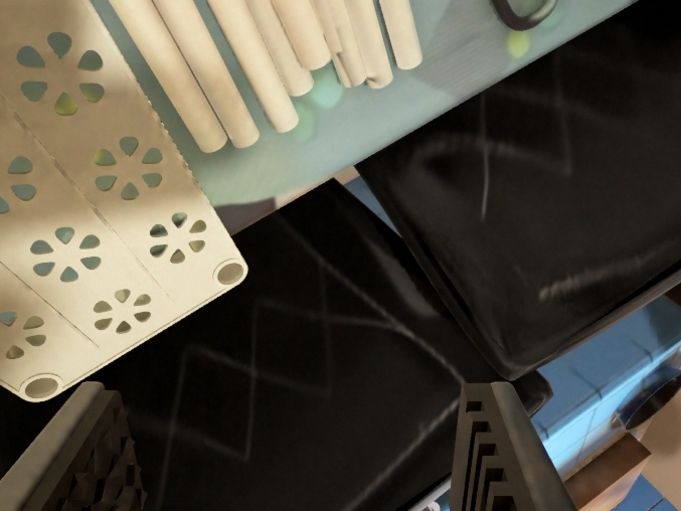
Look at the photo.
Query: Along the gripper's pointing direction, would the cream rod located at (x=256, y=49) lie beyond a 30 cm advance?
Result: no
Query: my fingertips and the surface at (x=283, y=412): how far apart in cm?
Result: approx 32.7 cm
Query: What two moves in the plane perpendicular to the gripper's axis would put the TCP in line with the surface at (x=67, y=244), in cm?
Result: Go 11.6 cm left and 3.1 cm down.
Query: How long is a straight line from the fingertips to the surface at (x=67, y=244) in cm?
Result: It measures 19.6 cm.
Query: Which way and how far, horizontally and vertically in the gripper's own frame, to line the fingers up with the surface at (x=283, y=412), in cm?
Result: Go 4.4 cm left and 20.4 cm down.
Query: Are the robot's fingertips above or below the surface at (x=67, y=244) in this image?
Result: In the image, the robot's fingertips are below the surface at (x=67, y=244).
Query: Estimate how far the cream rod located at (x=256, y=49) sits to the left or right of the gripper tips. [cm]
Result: About 3.9 cm left.
